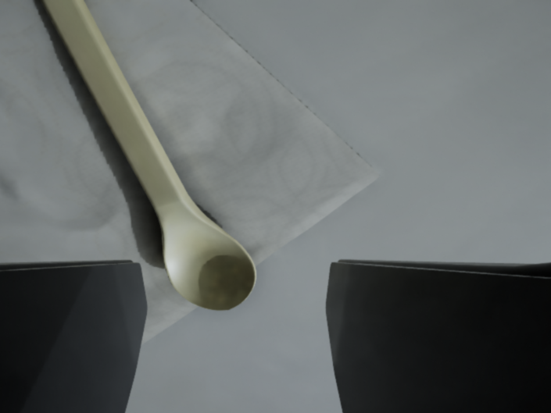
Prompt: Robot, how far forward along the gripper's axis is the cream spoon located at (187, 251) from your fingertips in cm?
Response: About 10.1 centimetres.

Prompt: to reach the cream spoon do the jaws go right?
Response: No.

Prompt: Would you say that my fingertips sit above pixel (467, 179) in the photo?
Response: No.

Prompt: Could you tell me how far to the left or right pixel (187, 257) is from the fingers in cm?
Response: 2.3 centimetres to the left.

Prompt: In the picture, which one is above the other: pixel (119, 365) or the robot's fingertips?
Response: The robot's fingertips.

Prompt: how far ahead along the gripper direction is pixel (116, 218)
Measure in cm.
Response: About 10.1 centimetres.

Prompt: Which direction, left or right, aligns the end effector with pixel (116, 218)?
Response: Left.

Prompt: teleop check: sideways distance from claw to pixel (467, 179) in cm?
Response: 8.6 centimetres to the right.

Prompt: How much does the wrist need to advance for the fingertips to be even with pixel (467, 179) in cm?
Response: About 10.8 centimetres.

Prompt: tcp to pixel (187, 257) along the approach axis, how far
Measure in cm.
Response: About 10.1 centimetres.

